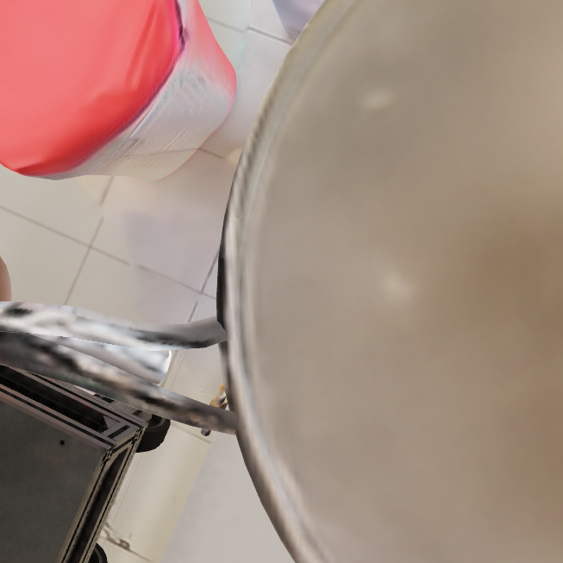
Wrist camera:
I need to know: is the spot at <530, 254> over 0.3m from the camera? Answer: No
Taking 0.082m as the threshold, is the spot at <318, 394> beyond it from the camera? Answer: Yes
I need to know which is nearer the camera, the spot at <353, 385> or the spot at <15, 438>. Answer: The spot at <353, 385>
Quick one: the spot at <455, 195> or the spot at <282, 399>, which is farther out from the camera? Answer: The spot at <282, 399>
